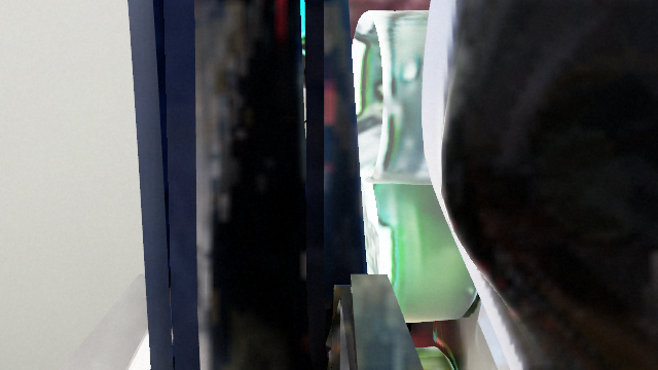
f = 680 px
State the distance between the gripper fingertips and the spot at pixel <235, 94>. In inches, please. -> 1.2
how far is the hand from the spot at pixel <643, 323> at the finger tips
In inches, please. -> 2.1
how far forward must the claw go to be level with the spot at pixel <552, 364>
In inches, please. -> 2.0
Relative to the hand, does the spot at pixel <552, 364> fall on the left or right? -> right
